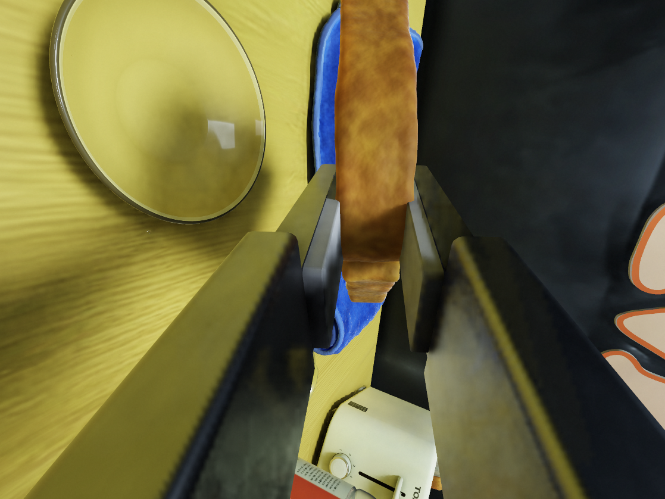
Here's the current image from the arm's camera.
Operator: Is the yellow saucer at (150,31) leftward or rightward of the gripper?
Robot: left
Operator: The yellow saucer: still ahead of the fingertips after they advance 3 cm in the direction they face?
Robot: yes
